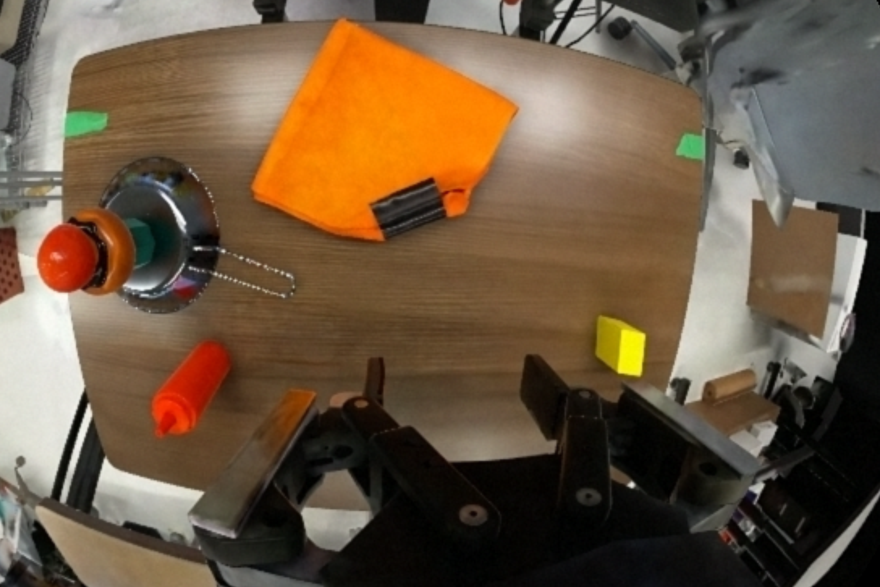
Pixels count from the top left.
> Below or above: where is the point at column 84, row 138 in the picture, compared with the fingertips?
above
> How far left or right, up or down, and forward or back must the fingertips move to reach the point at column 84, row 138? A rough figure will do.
12 inches left, 6 inches up and 5 inches forward
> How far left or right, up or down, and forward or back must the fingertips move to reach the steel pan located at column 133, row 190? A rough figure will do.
9 inches left, 4 inches up and 4 inches forward
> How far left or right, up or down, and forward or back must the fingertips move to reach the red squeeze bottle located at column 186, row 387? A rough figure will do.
7 inches left, 2 inches down and 2 inches forward
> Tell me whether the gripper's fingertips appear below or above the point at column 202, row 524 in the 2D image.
above
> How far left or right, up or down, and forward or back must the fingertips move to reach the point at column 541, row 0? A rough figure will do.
4 inches right, 11 inches up and 7 inches forward
